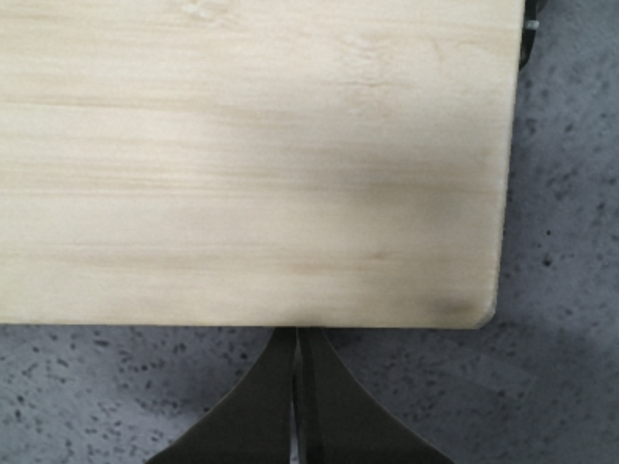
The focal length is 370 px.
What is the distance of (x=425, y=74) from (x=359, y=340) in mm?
85

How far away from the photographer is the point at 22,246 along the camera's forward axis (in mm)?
93

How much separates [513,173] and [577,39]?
0.046m

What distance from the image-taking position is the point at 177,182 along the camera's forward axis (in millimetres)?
96

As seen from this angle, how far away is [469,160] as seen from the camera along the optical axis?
10.4 centimetres

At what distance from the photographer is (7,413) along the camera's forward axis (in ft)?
0.384

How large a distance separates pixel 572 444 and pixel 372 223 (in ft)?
0.395

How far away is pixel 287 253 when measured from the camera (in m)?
0.101

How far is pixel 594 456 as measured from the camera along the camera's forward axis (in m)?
0.143

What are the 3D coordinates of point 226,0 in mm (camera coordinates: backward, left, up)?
(-93, 21, 58)

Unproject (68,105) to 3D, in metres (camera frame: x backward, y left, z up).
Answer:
(-0.091, 0.061, 0.032)

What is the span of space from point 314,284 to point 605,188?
107 millimetres

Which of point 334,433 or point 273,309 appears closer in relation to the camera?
point 334,433

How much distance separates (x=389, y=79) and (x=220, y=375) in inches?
4.15

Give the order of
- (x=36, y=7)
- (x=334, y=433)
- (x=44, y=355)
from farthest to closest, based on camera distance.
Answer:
(x=44, y=355), (x=36, y=7), (x=334, y=433)

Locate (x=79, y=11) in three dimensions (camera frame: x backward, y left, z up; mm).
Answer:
(-89, 57, 54)

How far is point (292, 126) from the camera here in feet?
0.321

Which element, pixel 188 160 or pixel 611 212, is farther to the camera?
pixel 611 212

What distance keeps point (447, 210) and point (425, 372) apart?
6.2 cm

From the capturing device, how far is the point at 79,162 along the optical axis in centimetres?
9.3

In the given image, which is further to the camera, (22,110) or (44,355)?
(44,355)

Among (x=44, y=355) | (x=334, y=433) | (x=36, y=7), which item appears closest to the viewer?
(x=334, y=433)

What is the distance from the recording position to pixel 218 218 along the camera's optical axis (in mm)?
98
